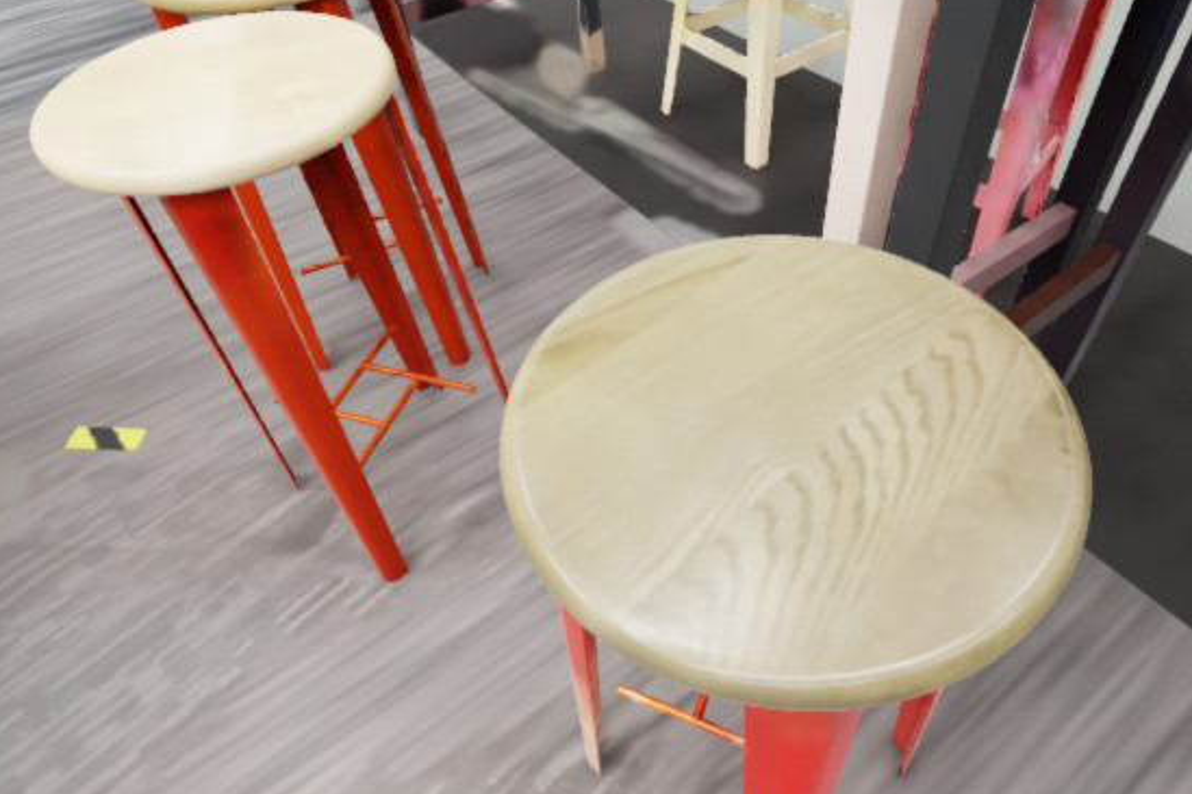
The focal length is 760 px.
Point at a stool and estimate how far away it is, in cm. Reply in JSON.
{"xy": [765, 53], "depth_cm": 166.0}
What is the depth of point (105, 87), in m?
0.750
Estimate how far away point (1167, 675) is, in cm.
99.6
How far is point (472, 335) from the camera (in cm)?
147.7
